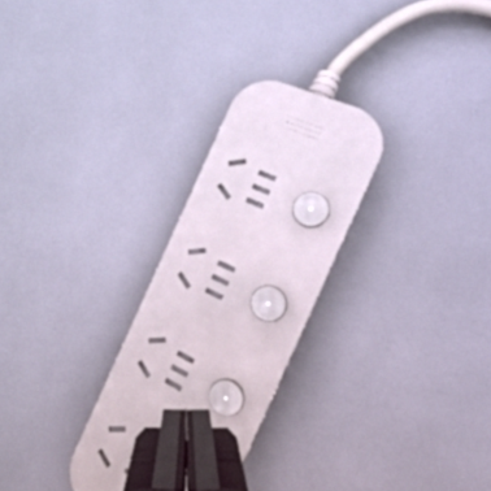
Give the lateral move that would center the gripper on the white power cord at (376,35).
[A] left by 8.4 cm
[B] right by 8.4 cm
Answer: B
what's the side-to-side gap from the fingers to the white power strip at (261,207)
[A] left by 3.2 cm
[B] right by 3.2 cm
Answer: B
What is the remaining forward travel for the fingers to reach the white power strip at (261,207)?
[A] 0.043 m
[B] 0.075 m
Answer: B
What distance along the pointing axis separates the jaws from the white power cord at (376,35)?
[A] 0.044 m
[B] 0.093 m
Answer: B
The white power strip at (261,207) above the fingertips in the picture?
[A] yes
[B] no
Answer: A
